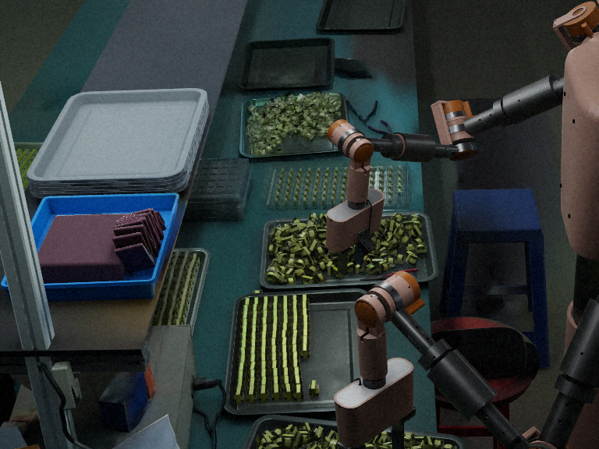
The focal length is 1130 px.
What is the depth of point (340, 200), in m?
2.746
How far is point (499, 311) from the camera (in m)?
3.575
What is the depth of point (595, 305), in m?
1.612
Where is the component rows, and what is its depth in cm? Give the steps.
Pixel: (246, 344)
Edges: (238, 346), (299, 352)
Apparent size = sqrt((299 - 238)^2 + (352 - 346)^2) = 61 px
Physical size: about 12.4 cm
Depth = focal length * physical size / apparent size = 1130 * 12.4 / 61 = 229.7 cm
